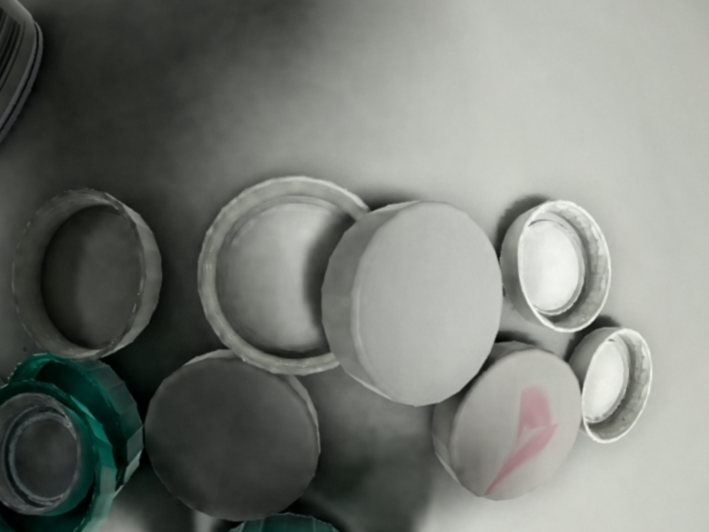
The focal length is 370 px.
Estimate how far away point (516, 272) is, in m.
0.076
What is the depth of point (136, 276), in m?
0.083
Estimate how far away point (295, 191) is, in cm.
7.8
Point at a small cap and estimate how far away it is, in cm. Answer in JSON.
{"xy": [28, 454], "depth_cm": 6.7}
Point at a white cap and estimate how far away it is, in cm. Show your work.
Location: (393, 310)
Endpoints: (411, 201), (411, 404)
Size in the image = 404 - 201 = 203 px
Actual size: about 3.7 cm
Depth = focal length * actual size / size in the image = 370 * 3.7 / 203 = 6.7 cm
